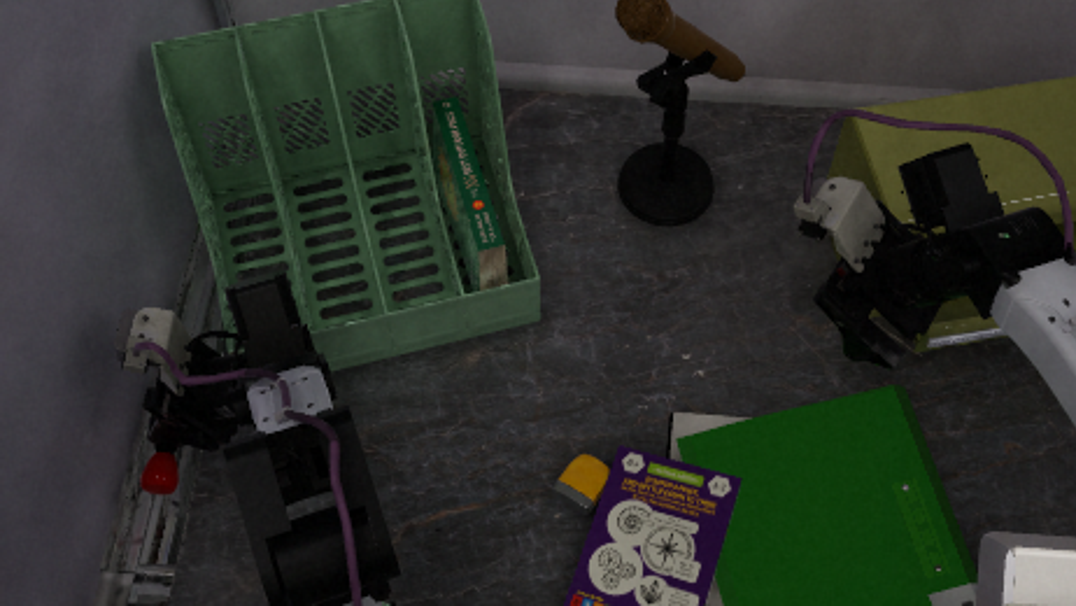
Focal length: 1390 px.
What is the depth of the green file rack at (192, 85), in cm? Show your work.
Real size ≈ 36.6 cm
Edges: (314, 11), (385, 358)
Apparent size = √((385 - 314)² + (358 - 11)²) = 354 px
Depth = focal length · real size / apparent size = 1390 · 36.6 / 354 = 143.7 cm
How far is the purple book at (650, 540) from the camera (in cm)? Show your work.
Real size ≈ 13.1 cm
Edges: (591, 523), (719, 561)
Apparent size = √((719 - 591)² + (561 - 523)²) = 134 px
Depth = focal length · real size / apparent size = 1390 · 13.1 / 134 = 135.9 cm
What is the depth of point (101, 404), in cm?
136.2
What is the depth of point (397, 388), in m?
1.474
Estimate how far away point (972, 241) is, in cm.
106.4
